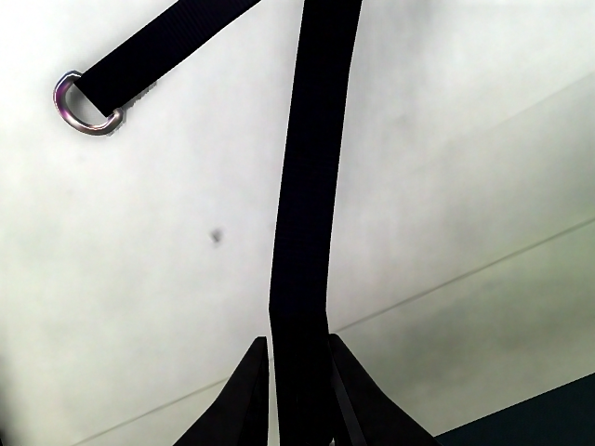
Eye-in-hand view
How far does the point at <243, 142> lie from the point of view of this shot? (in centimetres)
about 14.7 cm
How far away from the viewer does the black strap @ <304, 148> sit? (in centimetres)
about 10.3 cm
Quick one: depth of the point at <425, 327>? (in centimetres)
about 18.1 cm
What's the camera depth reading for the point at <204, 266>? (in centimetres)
about 16.8 cm
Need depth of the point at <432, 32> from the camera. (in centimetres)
about 13.3 cm
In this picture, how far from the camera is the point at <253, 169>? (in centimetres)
about 15.2 cm
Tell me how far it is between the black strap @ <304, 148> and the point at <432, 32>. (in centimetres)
about 7.8 cm
